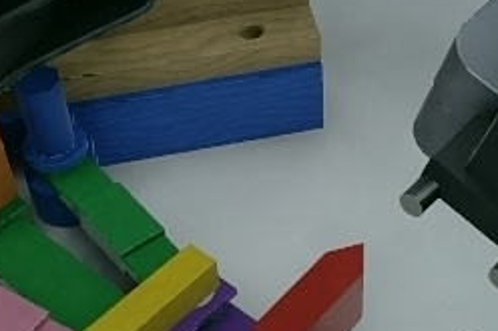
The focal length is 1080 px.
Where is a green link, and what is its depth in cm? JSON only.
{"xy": [89, 199], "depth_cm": 38.4}
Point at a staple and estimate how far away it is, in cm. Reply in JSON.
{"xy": [171, 281], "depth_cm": 33.8}
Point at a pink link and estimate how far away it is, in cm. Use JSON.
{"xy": [19, 319], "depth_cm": 35.2}
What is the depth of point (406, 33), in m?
0.474
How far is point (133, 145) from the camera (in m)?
0.429
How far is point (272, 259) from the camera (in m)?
0.398
